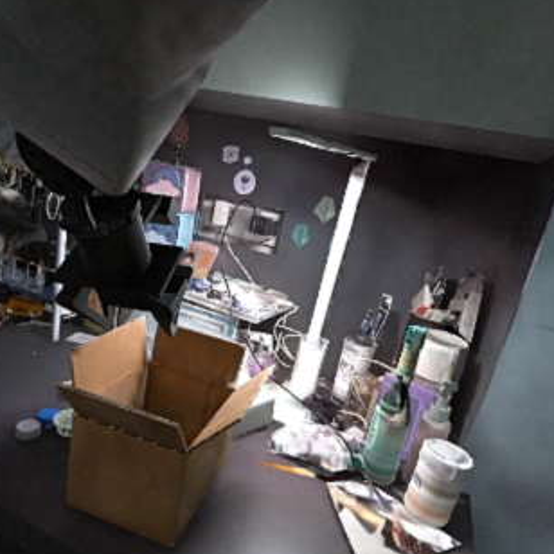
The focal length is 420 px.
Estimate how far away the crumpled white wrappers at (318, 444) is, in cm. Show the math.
True size ~ 14.0 cm
Opposite edges: (280, 429), (364, 463)
Size in pixels = sqrt((364 - 280)**2 + (463 - 429)**2) = 91 px
Depth = focal length * true size / size in pixels = 420 * 14.0 / 91 = 64.6 cm
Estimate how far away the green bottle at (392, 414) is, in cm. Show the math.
True size ~ 21.0 cm
Opposite edges: (373, 483), (411, 349)
Size in pixels = sqrt((411 - 373)**2 + (483 - 349)**2) = 139 px
Depth = focal length * true size / size in pixels = 420 * 21.0 / 139 = 63.5 cm
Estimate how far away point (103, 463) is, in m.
0.452
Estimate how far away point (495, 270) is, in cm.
77.5
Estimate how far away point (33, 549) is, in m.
0.455
